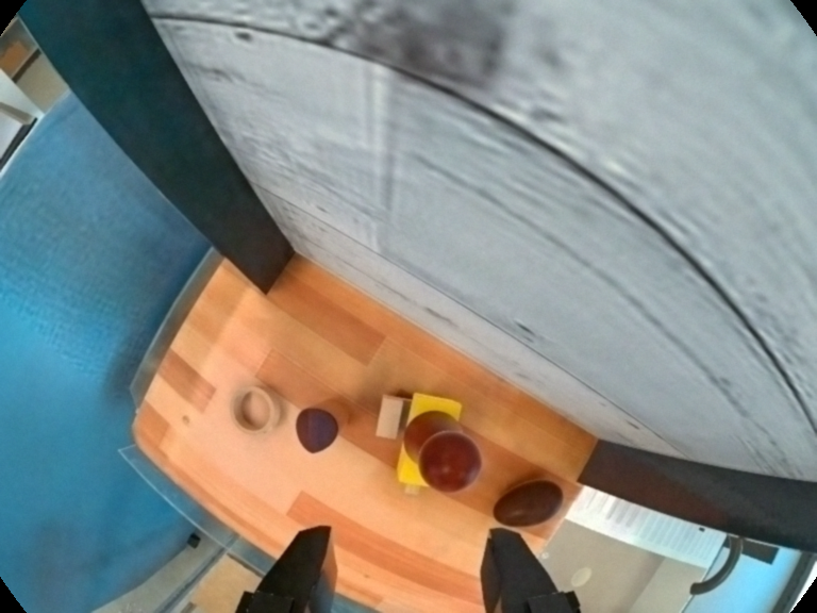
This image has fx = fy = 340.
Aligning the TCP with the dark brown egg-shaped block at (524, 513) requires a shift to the right.
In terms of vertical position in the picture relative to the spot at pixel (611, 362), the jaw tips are further down.
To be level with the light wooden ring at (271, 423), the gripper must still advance 131 mm.
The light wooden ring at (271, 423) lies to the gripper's left.
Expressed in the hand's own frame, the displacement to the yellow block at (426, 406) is 11 mm to the right, 3 mm up and 109 mm forward.
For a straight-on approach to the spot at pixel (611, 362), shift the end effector 77 mm to the right and 62 mm up.
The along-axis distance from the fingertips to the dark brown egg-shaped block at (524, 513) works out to 98 mm.
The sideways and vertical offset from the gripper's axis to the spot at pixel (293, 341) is 95 mm to the left and 27 mm up.
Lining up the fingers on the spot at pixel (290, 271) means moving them 101 mm to the left and 82 mm up.
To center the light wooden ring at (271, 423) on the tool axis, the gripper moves 106 mm to the left and 29 mm down.
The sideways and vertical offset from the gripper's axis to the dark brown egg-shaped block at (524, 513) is 89 mm to the right and 92 mm down.
